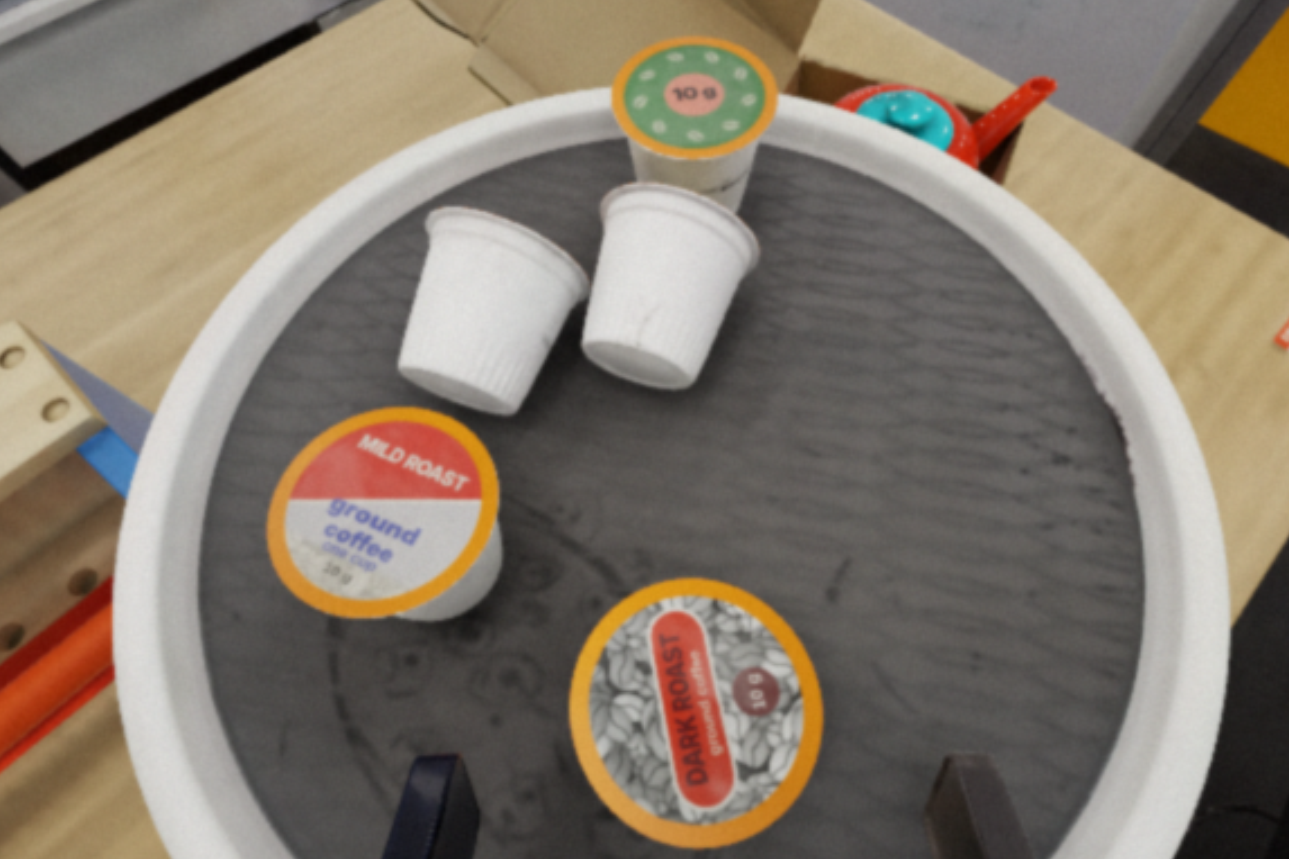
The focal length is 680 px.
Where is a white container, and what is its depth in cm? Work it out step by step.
Location: (723, 763)
Edges: (602, 620), (789, 807)
Apparent size = √((789 − 602)² + (807 − 620)²) = 264 px
Real size ≈ 5.0 cm
Distance = focal length × real size / apparent size = 680 × 5.0 / 264 = 12.9 cm
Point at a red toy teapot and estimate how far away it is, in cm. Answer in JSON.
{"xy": [972, 151], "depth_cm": 38.6}
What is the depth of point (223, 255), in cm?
45.7
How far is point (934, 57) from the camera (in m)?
0.540
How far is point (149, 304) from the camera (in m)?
0.441
